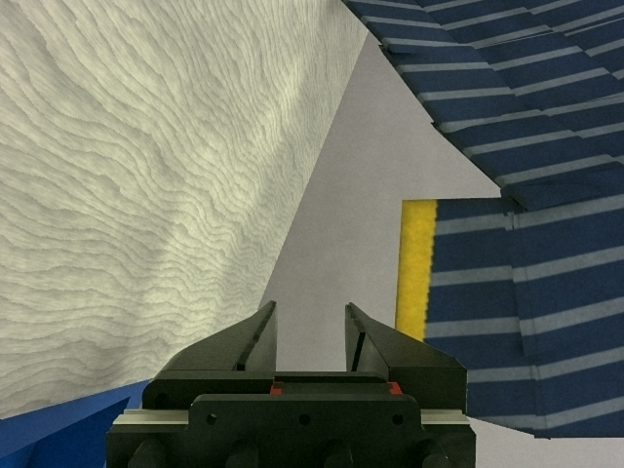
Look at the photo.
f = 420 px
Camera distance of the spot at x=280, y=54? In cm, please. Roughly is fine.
25 centimetres.
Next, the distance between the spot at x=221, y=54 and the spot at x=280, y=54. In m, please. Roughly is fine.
0.07 metres.
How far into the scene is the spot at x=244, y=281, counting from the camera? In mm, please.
338 millimetres.
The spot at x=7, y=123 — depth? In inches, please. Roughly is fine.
4 inches.
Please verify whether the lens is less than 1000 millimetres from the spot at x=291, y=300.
Yes.
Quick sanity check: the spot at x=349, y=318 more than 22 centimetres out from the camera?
No.
